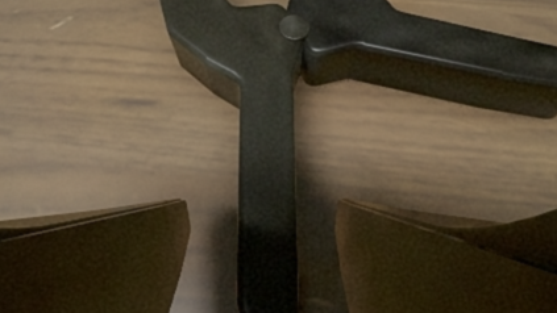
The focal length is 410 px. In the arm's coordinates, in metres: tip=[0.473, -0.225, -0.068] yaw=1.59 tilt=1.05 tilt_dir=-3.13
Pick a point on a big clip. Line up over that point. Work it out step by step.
Big clip: pixel (487, 69)
Spot straight below the gripper: (264, 225)
Offset right in the picture ≈ 0.068 m
Offset up in the picture ≈ 0.043 m
Picture right, in the arm's axes = (cos(yaw), sin(yaw)) = (cos(1.59), sin(1.59)) = (-0.019, 1.000)
Picture up, in the arm's axes = (-sin(yaw), cos(yaw)) = (-1.000, -0.019)
Move = offset right × picture right + offset up × picture up = 0.068 × (-0.019, 1.000) + 0.043 × (-1.000, -0.019) = (-0.044, 0.067) m
New position = tip + move = (0.473, -0.225) + (-0.044, 0.067) = (0.429, -0.158) m
Length of the move = √((-0.044)² + 0.067²) = 0.080 m
Lined up to begin with (within 0.02 m)? 0.080 ≥ 0.02, so no
